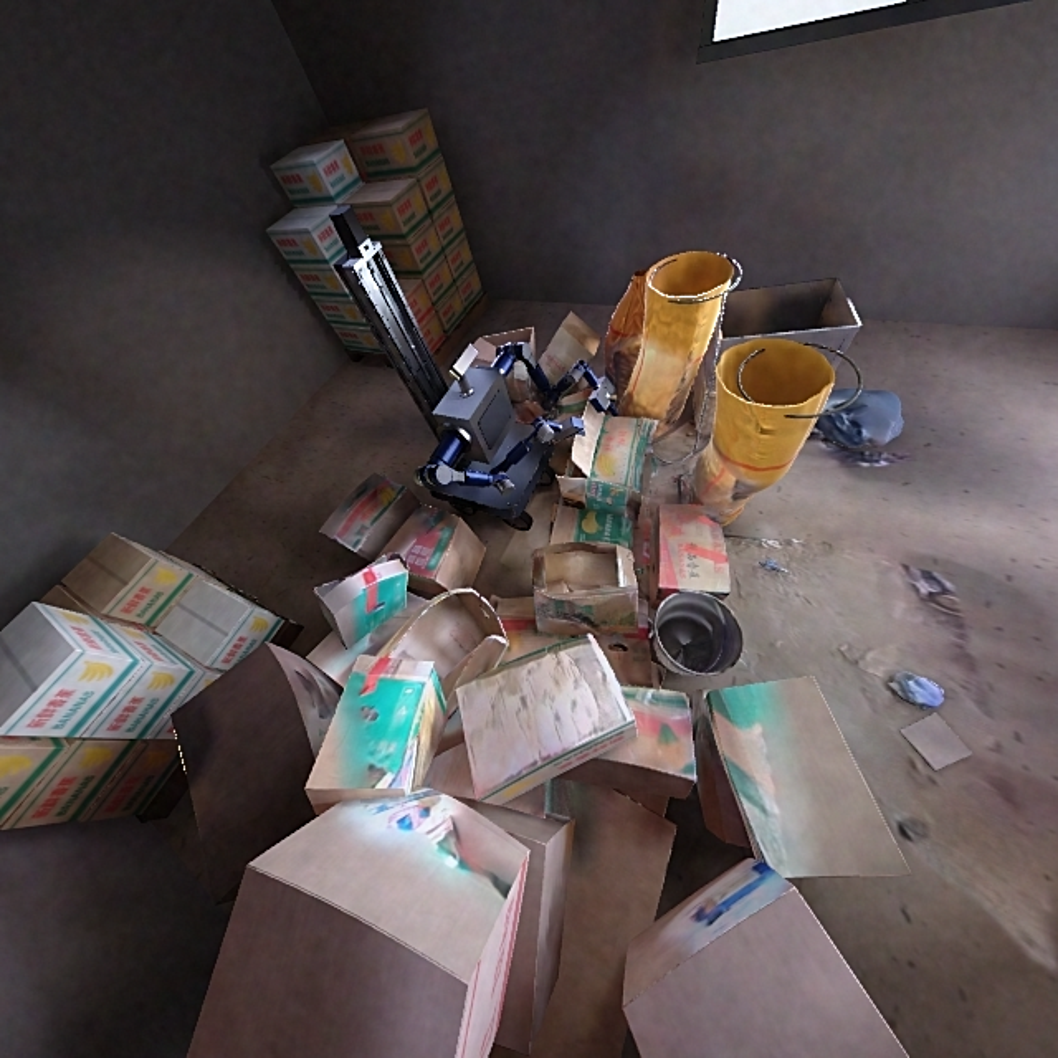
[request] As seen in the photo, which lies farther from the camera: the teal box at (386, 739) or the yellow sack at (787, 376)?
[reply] The yellow sack.
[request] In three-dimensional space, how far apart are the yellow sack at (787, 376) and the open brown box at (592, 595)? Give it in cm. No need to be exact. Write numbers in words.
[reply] One hundred three centimetres.
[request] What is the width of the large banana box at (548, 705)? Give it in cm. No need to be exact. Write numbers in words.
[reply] Forty-five centimetres.
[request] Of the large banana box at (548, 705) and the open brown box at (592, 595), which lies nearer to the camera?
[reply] The large banana box.
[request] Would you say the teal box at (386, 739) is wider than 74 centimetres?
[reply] No.
